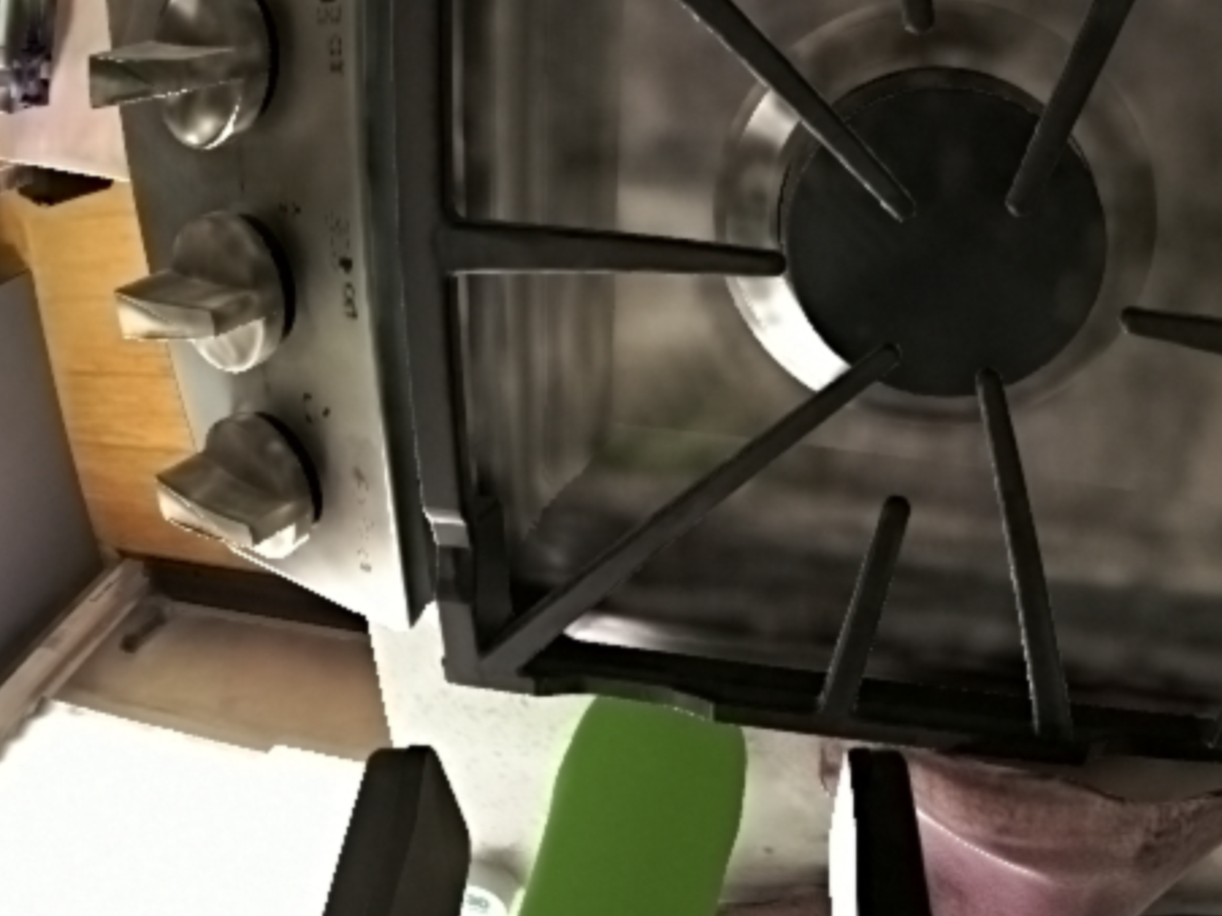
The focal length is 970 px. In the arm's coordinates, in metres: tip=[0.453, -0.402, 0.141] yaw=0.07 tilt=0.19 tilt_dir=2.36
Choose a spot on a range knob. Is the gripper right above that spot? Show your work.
Range knob: pixel (277, 475)
Going straight down, the gripper lands at: (784, 269)
Gap right in the picture ≈ -0.154 m
Gap up in the picture ≈ -0.049 m
Picture right, in the arm's axes = (cos(yaw), sin(yaw)) = (cos(0.07), sin(0.07)) = (0.998, 0.070)
Picture up, in the arm's axes = (-sin(yaw), cos(yaw)) = (-0.070, 0.998)
Move = gap right × picture right + gap up × picture up = -0.154 × (0.998, 0.070) + (-0.049) × (-0.070, 0.998) = (-0.150, -0.060) m
Goal = tip + move = (0.453, -0.402) + (-0.150, -0.060) = (0.303, -0.462) m
Length of the move = √((-0.150)² + (-0.060)²) = 0.162 m
Lined up (within 0.02 m)? 0.162 ≥ 0.02, so no
